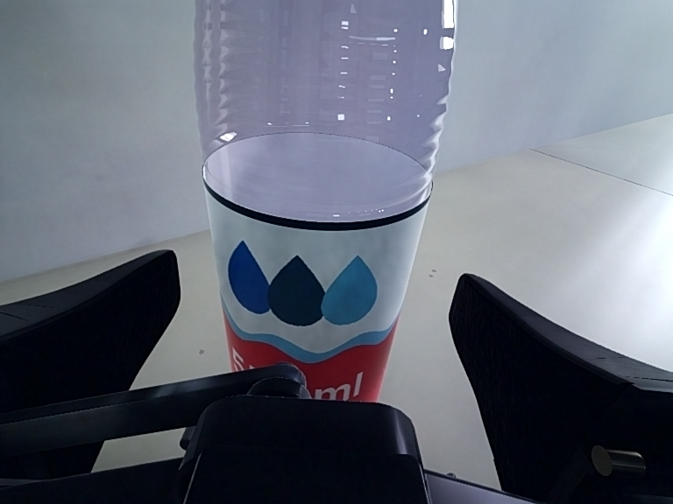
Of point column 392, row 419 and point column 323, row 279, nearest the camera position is point column 392, row 419.
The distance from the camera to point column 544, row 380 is 3.0 inches.
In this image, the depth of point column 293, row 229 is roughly 2.9 inches.
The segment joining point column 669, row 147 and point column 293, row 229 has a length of 36.8 inches.
